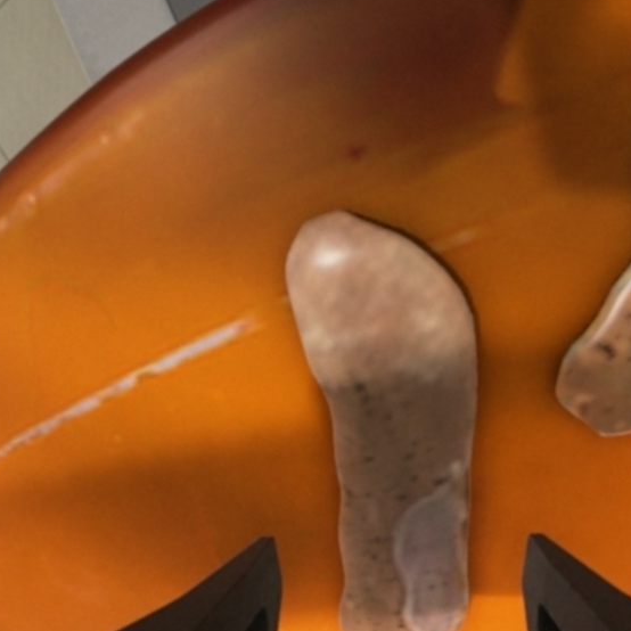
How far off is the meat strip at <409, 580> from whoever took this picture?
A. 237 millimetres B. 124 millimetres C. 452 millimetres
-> B.
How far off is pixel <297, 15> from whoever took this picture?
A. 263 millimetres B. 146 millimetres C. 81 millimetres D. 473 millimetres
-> C.
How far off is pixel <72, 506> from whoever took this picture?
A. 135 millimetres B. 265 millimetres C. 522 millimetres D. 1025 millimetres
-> A.
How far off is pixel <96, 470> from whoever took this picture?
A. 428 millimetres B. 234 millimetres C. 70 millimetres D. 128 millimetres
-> D.
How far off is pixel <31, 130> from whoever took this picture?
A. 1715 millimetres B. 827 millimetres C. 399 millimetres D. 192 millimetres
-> B.
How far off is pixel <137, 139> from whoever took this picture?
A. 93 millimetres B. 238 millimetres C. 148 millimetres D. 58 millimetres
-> A.
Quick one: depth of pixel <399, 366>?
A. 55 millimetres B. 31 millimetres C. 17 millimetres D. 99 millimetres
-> D.
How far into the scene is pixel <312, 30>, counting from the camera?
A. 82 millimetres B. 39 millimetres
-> A.
